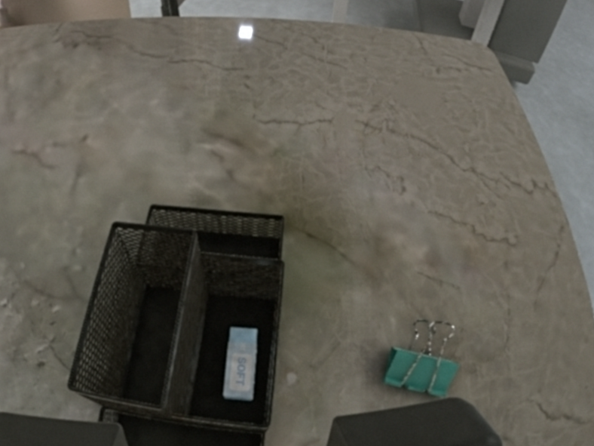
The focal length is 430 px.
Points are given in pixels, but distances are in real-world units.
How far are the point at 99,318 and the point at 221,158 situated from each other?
210 millimetres

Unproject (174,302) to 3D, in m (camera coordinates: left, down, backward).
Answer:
(0.091, 0.061, -0.309)

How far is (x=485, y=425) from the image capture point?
0.047 meters

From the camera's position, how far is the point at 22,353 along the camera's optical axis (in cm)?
27.2

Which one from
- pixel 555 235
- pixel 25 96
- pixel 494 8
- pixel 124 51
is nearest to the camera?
pixel 555 235

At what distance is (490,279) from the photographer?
1.144 ft

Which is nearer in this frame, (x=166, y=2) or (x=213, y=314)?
(x=213, y=314)

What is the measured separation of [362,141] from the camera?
0.419 m

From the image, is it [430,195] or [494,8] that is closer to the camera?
[430,195]

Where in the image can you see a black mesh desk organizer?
[200, 264]

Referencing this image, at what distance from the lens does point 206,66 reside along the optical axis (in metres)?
0.465

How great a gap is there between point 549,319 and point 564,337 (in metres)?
0.023

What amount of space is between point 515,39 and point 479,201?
157.5 centimetres

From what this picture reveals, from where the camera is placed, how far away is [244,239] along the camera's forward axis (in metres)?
0.342

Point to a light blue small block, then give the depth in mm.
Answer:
[243, 343], 289 mm

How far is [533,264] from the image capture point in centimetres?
36.1

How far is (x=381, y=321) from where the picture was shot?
0.321 metres

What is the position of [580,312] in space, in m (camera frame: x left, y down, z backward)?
(-0.267, 0.086, -0.337)

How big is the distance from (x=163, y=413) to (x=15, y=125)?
1.231ft
